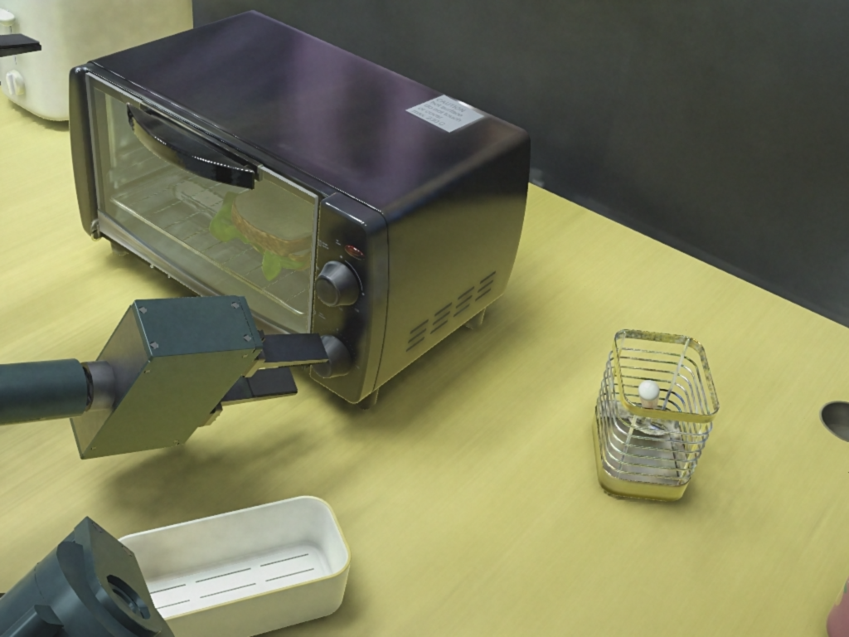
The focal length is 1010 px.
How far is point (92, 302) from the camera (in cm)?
95.8
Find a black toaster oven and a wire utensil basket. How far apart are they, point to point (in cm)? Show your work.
Black toaster oven: pixel (416, 240), depth ≈ 79.3 cm
Wire utensil basket: pixel (624, 466), depth ≈ 85.5 cm
Gap across the image ≈ 25.5 cm
Depth gap = 85.5 - 79.3 = 6.2 cm
Distance = √(gap across the image² + depth gap²) = √(25.5² + 6.2²) = 26.2 cm
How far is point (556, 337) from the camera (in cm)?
99.3
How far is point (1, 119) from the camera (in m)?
1.21
